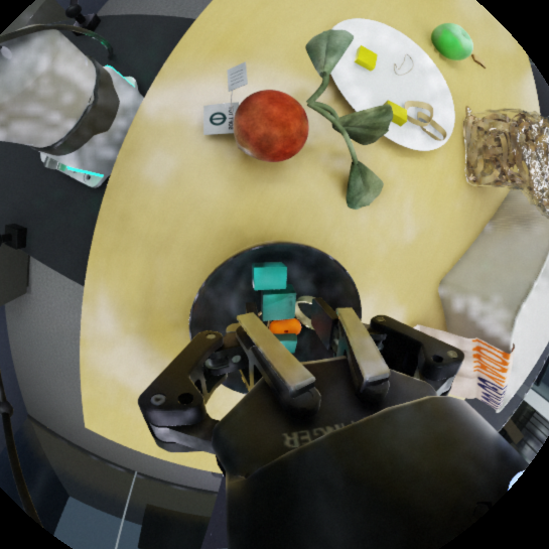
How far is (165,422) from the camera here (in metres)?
0.062

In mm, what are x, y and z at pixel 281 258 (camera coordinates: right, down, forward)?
(8, -18, 262)

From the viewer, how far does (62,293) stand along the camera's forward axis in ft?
3.722

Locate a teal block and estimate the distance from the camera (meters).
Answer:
(271, 275), 0.237 meters

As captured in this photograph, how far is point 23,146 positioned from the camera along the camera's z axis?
0.691 ft

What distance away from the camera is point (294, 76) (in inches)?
8.29

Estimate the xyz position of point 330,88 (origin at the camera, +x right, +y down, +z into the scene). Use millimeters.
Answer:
(75, -227, 220)

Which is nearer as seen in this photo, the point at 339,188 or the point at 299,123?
the point at 299,123

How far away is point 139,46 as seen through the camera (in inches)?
8.34

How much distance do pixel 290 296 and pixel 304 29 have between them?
353 millimetres

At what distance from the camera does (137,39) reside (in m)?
0.205

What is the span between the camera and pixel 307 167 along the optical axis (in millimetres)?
245

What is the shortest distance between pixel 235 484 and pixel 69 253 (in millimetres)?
430

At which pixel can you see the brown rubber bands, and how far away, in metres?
(412, 104), 0.232 metres

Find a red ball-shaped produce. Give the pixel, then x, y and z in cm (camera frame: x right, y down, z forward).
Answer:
[257,130], at (-1.2, -11.6, 16.5)

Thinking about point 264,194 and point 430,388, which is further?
point 264,194

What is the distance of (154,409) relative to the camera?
61mm

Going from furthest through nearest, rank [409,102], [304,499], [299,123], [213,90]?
[409,102] → [213,90] → [299,123] → [304,499]

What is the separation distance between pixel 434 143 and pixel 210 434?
0.379 meters

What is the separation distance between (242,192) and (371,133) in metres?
0.152
